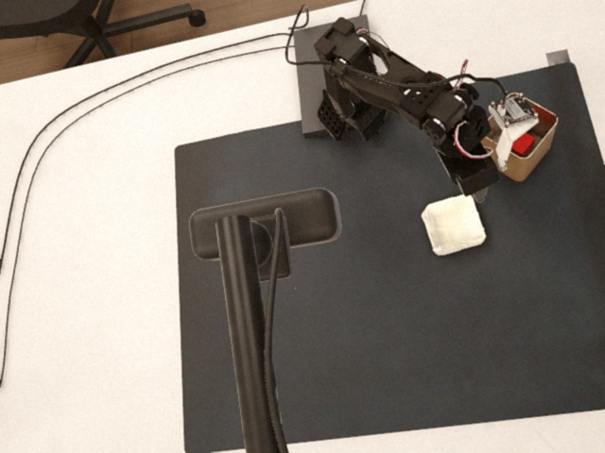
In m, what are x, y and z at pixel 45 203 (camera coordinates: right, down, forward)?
(-0.440, -0.040, 1.069)

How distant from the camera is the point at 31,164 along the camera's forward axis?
110.3 cm

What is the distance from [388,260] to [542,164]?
254 mm

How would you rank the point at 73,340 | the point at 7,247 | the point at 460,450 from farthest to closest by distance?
the point at 7,247, the point at 73,340, the point at 460,450

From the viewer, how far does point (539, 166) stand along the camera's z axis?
2.885ft

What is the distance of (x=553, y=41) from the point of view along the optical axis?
935 millimetres

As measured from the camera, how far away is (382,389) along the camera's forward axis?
837 mm

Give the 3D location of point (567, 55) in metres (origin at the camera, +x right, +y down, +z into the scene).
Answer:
(0.392, -0.254, 0.923)

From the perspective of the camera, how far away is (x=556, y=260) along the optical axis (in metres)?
0.834

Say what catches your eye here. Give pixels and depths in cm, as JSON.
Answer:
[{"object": "white crumpled sheet", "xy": [448, 224], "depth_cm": 88.4}]

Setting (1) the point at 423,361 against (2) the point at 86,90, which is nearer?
(1) the point at 423,361

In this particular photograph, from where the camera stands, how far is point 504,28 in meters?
0.961

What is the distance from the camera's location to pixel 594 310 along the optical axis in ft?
2.636

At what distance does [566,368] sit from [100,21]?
176.5 cm

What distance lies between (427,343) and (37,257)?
651 millimetres

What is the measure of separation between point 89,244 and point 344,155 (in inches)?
17.39

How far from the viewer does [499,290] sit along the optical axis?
840mm

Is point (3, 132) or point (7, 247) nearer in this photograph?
point (7, 247)
